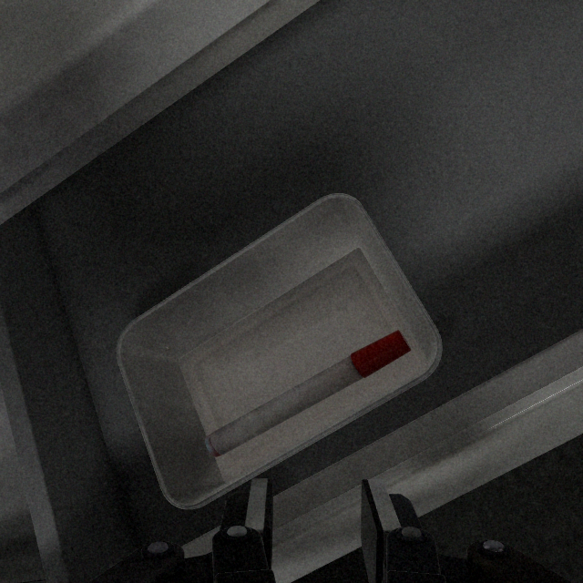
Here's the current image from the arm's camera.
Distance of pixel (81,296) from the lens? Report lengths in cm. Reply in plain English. Pixel (81,296) appears at a camera distance of 48.1 cm.
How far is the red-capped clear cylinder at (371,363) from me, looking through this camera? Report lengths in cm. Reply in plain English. From where the picture was taken, the red-capped clear cylinder at (371,363) is about 36.6 cm away.
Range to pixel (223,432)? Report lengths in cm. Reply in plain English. The depth of pixel (223,432) is 38.7 cm.
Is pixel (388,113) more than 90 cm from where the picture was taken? No.
